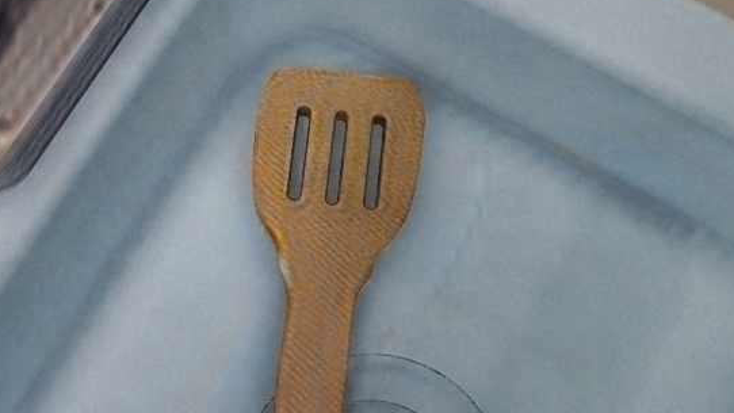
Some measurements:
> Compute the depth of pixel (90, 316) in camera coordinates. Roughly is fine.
Around 10 in
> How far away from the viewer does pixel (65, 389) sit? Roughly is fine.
Around 10 in
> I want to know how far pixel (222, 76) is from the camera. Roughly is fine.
Around 10 in
